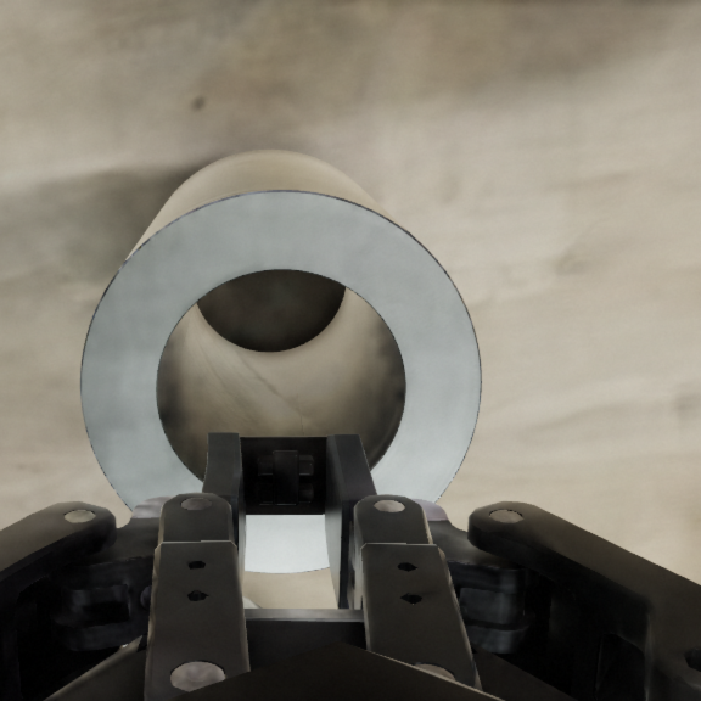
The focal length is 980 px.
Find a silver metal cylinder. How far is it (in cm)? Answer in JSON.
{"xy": [404, 335], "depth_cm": 24.4}
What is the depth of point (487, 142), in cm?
38.2
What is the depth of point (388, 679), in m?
0.073
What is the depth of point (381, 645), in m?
0.115
